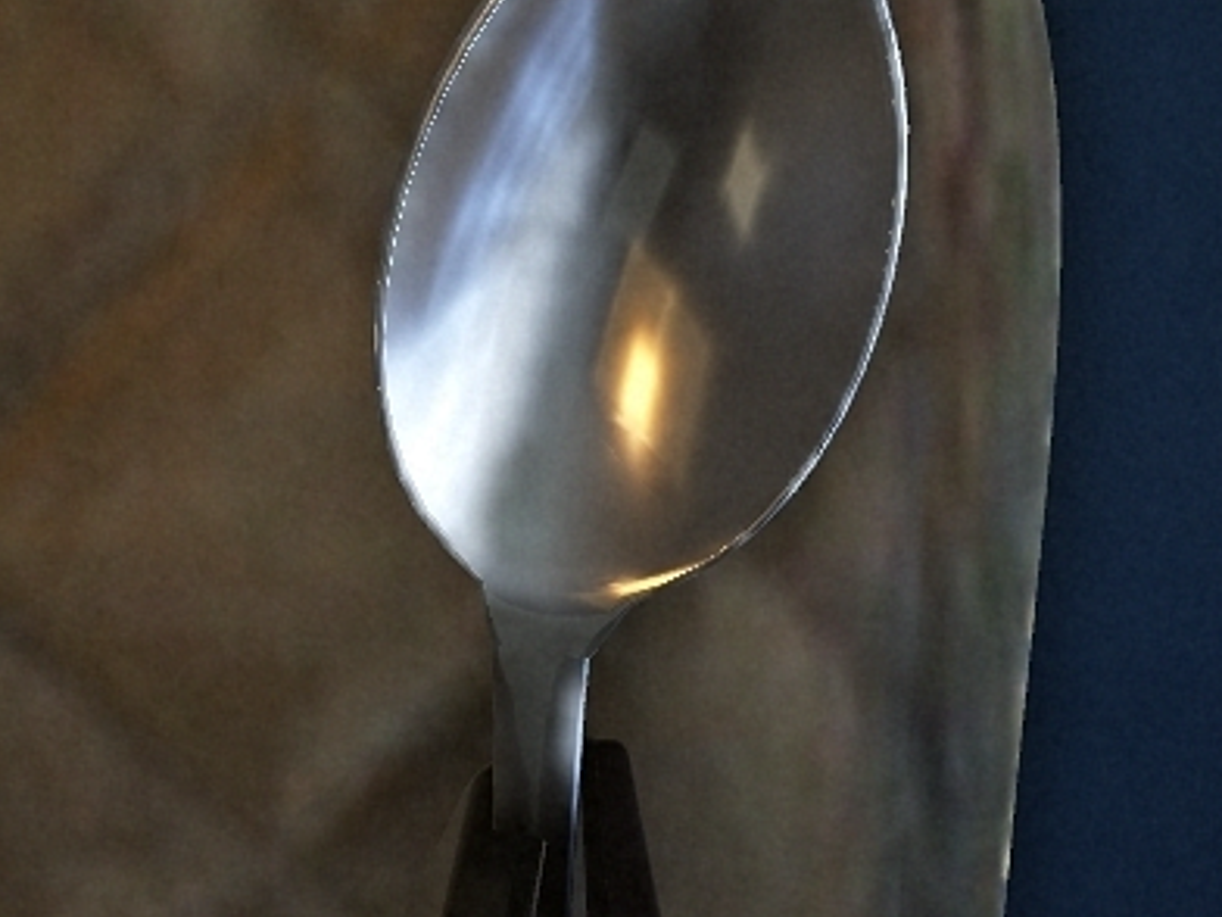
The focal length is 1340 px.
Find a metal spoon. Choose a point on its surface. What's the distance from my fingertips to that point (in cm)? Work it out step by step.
Where the fingertips would meet: at (521, 828), depth ≈ 11.6 cm
Metal spoon: at (606, 98), depth ≈ 9.2 cm
Ahead = object depth − fingertip depth = 9.2 − 11.6 = -2.4 cm
Right of the fingertips ≈ 0.4 cm
Down from the fingertips ≈ -5.8 cm
Distance = √(ahead² + right² + down²) = √((-2.4)² + 0.4² + (-5.8)²) = 6.3 cm
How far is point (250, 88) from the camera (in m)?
0.11
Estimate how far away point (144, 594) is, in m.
0.12
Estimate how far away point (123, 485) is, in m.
0.12
